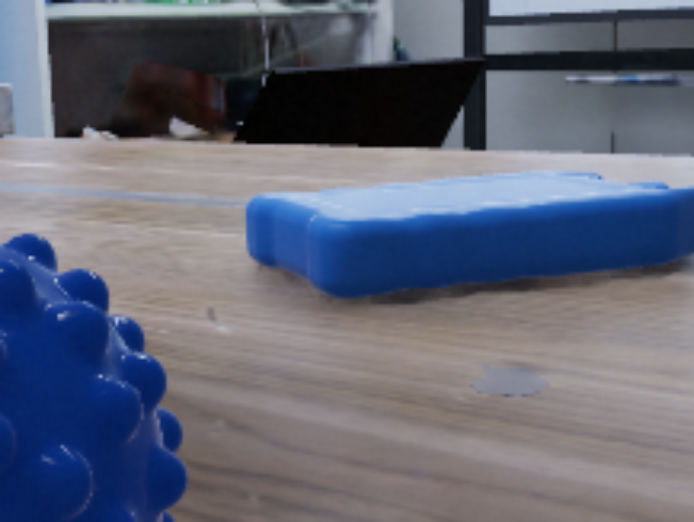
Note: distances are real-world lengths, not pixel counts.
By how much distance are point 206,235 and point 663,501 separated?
33.8 centimetres

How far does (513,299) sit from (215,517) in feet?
0.62

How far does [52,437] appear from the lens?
131 millimetres

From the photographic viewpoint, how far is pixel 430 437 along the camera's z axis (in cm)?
26.3

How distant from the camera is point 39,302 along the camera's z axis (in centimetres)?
14.0

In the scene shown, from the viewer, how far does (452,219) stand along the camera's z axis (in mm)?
403

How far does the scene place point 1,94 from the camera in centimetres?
116.8

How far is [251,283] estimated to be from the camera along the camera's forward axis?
1.416ft

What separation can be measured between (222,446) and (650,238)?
0.689 feet

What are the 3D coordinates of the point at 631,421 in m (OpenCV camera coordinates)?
(0.056, 0.032, 0.271)

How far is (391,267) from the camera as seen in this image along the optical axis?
39.7 centimetres

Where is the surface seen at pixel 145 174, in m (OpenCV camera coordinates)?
(-0.121, -0.052, 0.799)

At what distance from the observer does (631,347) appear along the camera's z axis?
13.05 inches

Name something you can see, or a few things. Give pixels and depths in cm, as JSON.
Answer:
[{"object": "blue ice pack", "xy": [350, 264], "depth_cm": 39.2}]
